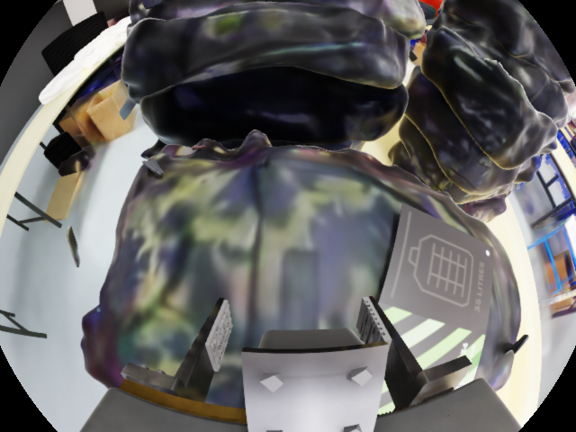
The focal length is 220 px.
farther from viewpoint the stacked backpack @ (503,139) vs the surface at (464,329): the stacked backpack @ (503,139)
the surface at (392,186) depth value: 24.1 cm
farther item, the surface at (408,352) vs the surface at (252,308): the surface at (252,308)
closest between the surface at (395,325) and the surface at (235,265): the surface at (395,325)
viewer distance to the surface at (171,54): 18.5 cm
